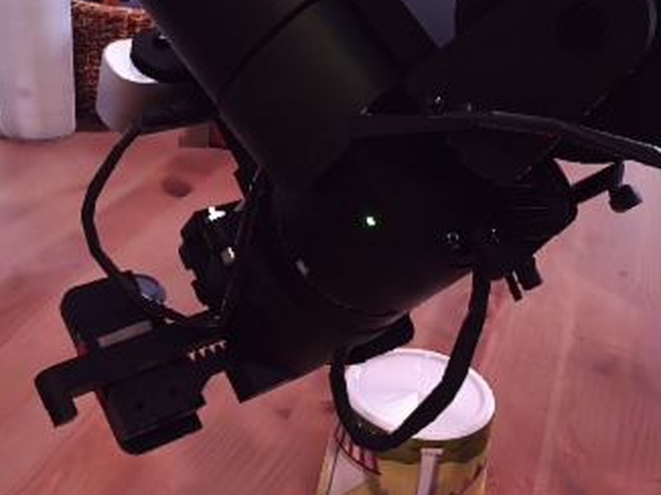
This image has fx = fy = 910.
> What's the range from the camera to pixel (343,55) (metres)? No need to be exact. Digits only.
0.22
> What's the range from the camera to pixel (43,390) (metres)? No need to be exact. Digits only.
0.27
> What's the range from the camera to pixel (43,171) (metres)? No need to be exact. Digits only.
0.79
> What's the range from the camera to pixel (568,291) (metres)? No need to be exact. Digits only.
0.69
> What's the range from the camera to pixel (144,197) (metres)? No need to be exact. Digits only.
0.76
